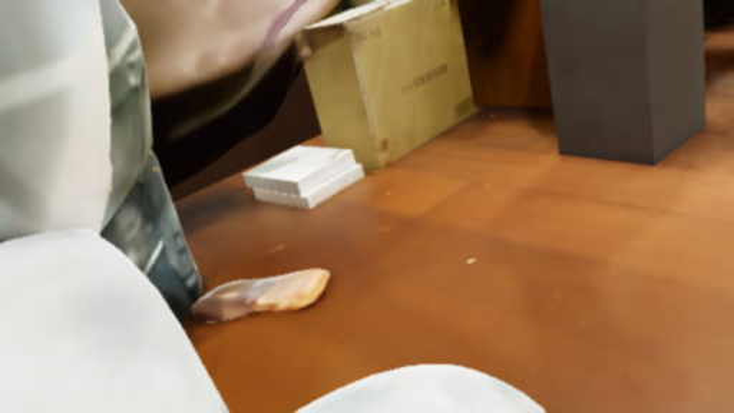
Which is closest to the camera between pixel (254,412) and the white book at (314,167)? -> pixel (254,412)
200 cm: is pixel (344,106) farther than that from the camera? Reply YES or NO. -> NO
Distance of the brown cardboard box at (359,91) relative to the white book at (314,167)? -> 14 cm
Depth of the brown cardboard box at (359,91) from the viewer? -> 96 cm
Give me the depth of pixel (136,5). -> 84 cm
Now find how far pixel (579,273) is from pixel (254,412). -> 34 cm
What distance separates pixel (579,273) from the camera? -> 61 cm
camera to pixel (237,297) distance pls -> 69 cm
